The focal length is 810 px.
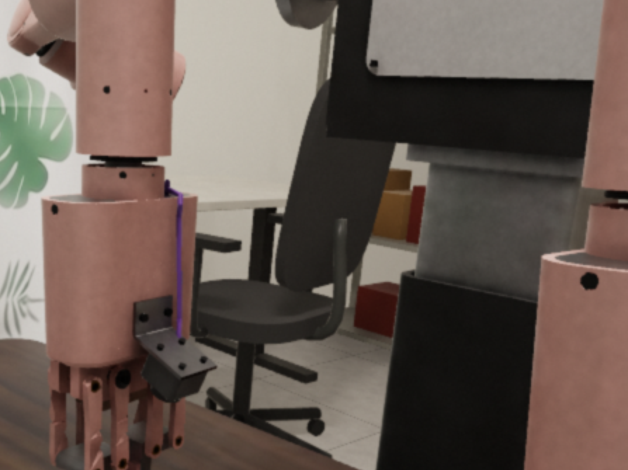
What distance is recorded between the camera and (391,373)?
0.73 metres

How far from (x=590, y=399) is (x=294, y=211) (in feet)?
5.73

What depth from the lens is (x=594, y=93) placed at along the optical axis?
0.28 m

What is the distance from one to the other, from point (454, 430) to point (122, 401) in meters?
0.37

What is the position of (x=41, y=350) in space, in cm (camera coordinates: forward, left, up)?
(86.8, 30.6, -12.9)

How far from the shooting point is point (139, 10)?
0.37 meters

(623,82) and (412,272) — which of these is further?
(412,272)

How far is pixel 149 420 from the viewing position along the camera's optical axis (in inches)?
16.58

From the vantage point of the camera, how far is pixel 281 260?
6.641 ft

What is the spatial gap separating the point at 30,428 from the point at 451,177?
411 mm

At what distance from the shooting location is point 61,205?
365 millimetres

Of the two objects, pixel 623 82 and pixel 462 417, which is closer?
pixel 623 82

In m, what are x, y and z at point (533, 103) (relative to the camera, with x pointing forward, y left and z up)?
(0.629, -0.154, 0.093)

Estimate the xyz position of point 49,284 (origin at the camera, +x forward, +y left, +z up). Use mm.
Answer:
(376, 127, -23)

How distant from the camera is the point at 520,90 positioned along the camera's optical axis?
634 millimetres

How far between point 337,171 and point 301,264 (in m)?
0.25

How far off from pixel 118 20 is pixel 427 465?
1.611 ft

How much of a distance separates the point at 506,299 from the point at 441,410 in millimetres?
112

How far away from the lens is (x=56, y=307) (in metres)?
0.37

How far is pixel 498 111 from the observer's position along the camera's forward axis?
0.64 metres
